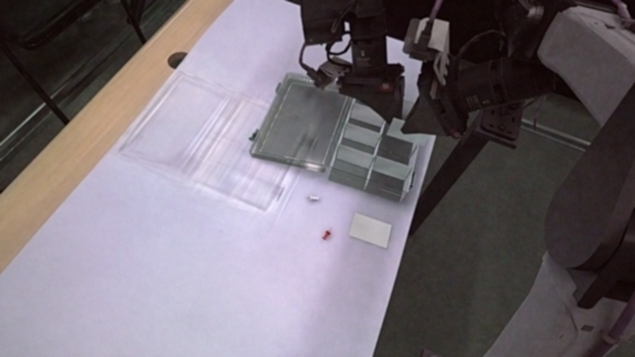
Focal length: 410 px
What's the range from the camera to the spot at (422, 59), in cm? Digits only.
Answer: 48.4
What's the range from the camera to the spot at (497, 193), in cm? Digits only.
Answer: 146.7
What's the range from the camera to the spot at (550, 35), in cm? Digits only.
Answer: 38.3
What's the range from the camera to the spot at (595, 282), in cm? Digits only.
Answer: 25.0
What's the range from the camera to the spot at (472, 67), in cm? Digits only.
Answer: 51.0
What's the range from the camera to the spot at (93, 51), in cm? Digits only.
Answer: 158.8
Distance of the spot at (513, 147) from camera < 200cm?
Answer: yes
